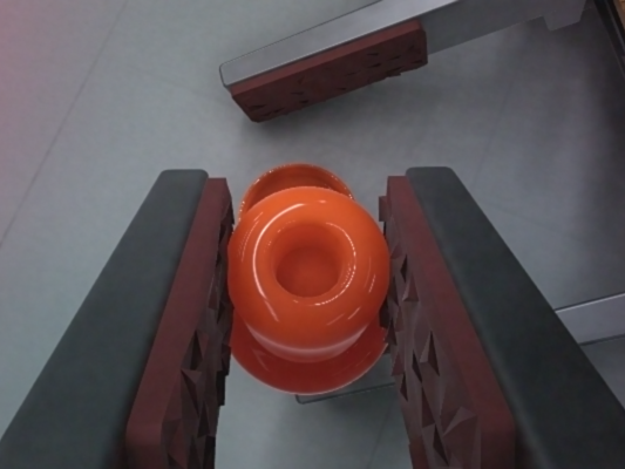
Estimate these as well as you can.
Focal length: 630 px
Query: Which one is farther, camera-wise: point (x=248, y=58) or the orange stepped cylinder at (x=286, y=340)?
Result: point (x=248, y=58)
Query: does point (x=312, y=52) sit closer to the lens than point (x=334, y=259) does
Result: no
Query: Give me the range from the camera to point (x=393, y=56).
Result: 12.8 centimeters
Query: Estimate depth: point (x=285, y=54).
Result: 12.5 centimeters
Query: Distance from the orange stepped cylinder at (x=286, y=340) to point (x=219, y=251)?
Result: 1.2 centimeters
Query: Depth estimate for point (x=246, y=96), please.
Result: 12.8 centimeters
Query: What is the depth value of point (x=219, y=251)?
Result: 6.0 centimeters
